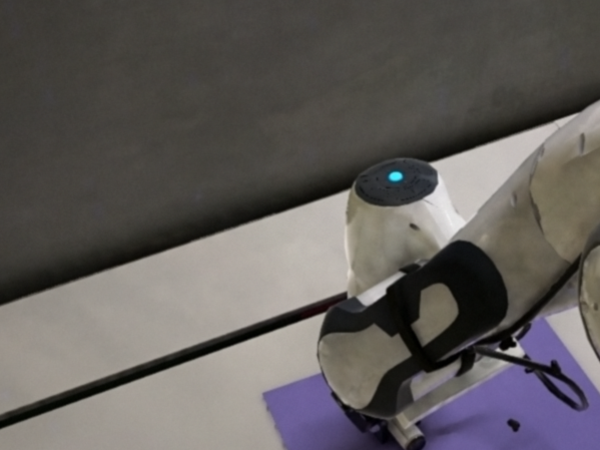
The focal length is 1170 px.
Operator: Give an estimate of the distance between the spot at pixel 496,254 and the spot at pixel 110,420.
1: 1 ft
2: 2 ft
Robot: 2
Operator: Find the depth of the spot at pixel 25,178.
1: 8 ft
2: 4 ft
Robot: 2
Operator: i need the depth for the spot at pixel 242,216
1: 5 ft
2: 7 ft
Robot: 1
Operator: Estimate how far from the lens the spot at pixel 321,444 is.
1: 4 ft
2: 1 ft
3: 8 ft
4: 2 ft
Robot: 1
